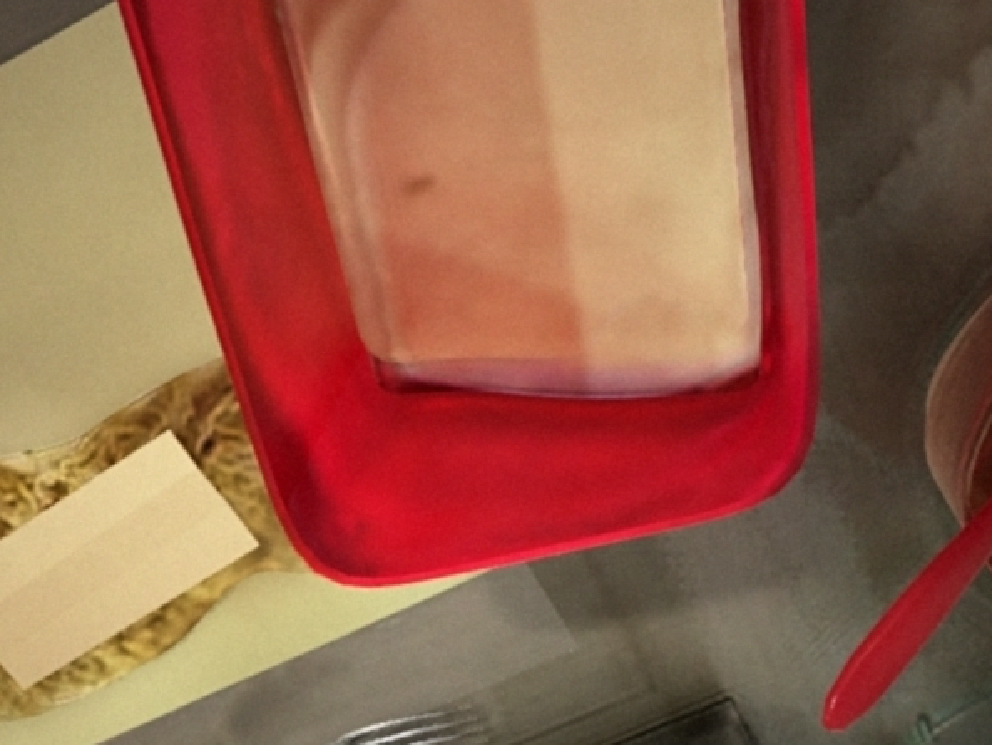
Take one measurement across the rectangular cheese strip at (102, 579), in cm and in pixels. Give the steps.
Actual span: about 4.8 cm
Edge pixels: (54, 504), (131, 623)
Span in the image = sqrt((131 - 54)^2 + (623 - 504)^2) = 142 px
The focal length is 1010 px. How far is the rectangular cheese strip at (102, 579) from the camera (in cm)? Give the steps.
Depth = focal length * actual span / span in the image = 1010 * 4.8 / 142 = 34.1 cm
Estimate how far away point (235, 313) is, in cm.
20.4
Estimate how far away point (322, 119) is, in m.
0.239
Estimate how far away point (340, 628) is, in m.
0.363
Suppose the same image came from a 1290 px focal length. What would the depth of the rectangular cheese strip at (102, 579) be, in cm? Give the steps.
Depth = focal length * actual span / span in the image = 1290 * 4.8 / 142 = 43.6 cm
